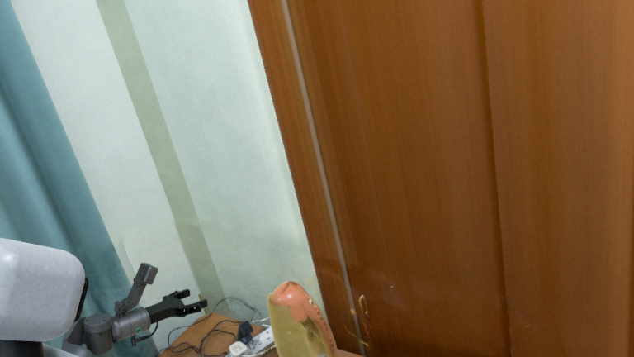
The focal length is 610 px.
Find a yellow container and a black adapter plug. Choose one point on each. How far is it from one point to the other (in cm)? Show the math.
Yellow container: at (303, 326), depth ≈ 144.3 cm
Black adapter plug: at (245, 338), depth ≈ 160.7 cm
Offset across the image ≈ 17.1 cm
Depth offset = 160.7 - 144.3 = 16.4 cm
Distance = sqrt(offset across the image^2 + depth offset^2) = sqrt(17.1^2 + 16.4^2) = 23.7 cm
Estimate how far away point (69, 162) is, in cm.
142.0
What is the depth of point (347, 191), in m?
1.367
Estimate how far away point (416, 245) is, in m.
1.343
